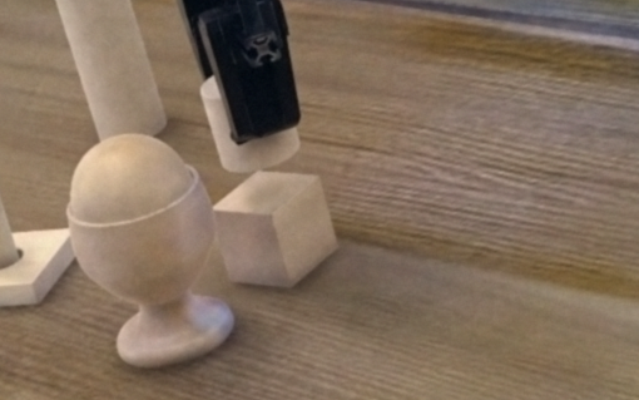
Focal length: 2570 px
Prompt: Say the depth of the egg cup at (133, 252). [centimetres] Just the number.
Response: 85.8

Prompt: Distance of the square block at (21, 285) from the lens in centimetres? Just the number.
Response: 95.0

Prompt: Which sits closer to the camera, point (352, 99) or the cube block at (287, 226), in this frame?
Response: cube block at (287, 226)

